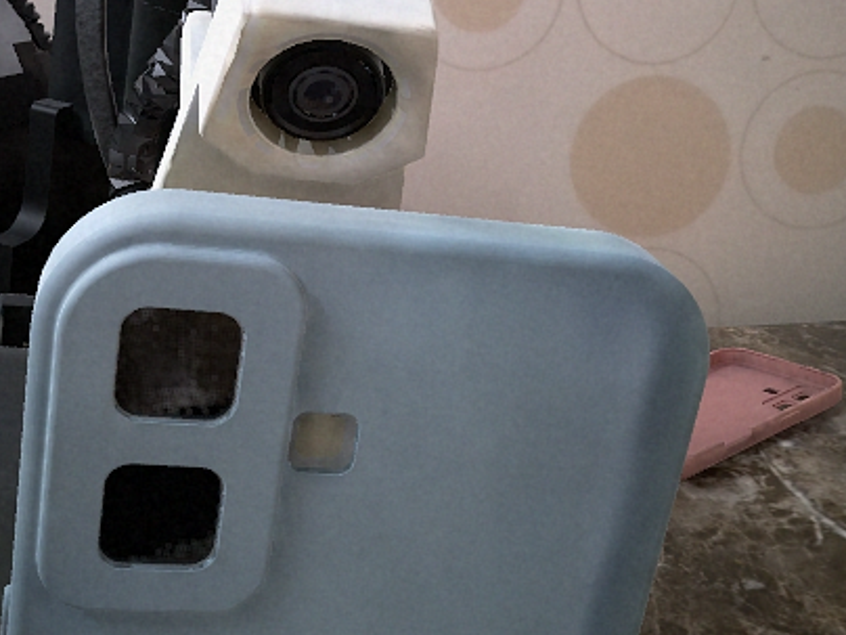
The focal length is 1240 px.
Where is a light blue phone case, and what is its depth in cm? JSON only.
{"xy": [604, 357], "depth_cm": 13.5}
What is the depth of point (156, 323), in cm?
12.4
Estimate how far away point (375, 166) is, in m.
0.195
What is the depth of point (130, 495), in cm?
13.0
